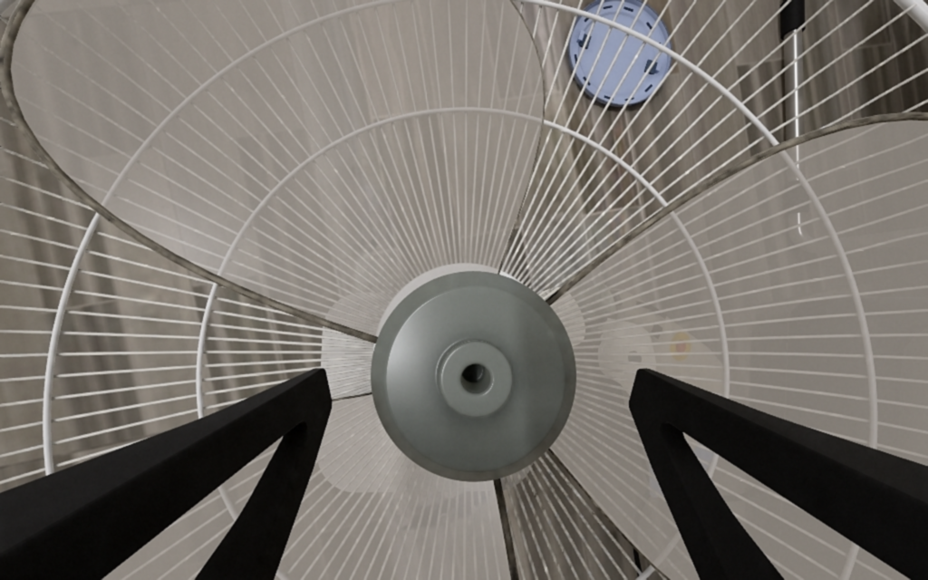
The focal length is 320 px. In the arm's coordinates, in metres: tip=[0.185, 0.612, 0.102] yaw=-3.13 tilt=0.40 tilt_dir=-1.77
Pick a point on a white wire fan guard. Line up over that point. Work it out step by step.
White wire fan guard: at (914, 7)
Where the gripper would land: (473, 368)
Gap right in the picture: about 0.169 m
Gap up in the picture: about 0.135 m
Picture right, in the arm's axes = (cos(yaw), sin(yaw)) = (cos(-3.13), sin(-3.13)) = (-1.000, -0.012)
Picture up, in the arm's axes = (-sin(yaw), cos(yaw)) = (0.012, -1.000)
Move = gap right * picture right + gap up * picture up = 0.169 * (-1.000, -0.012) + 0.135 * (0.012, -1.000) = (-0.167, -0.137) m
Target = tip + move = (0.185, 0.612) + (-0.167, -0.137) = (0.018, 0.475) m
Distance to move = sqrt((-0.167)^2 + (-0.137)^2) = 0.216 m
Lined up before moving (within 0.02 m)? 0.216 >= 0.02, so no
